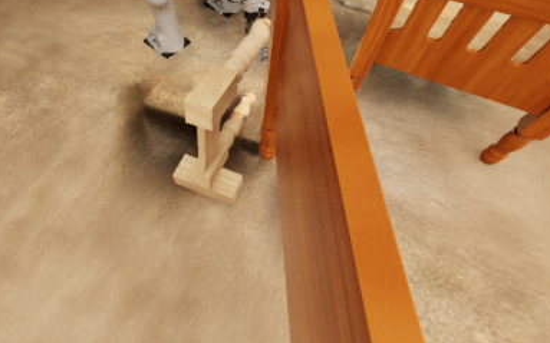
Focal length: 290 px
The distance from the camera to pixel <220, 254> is 101.7 cm.
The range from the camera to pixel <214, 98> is 66.9 cm.
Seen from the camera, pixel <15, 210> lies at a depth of 97.1 cm.
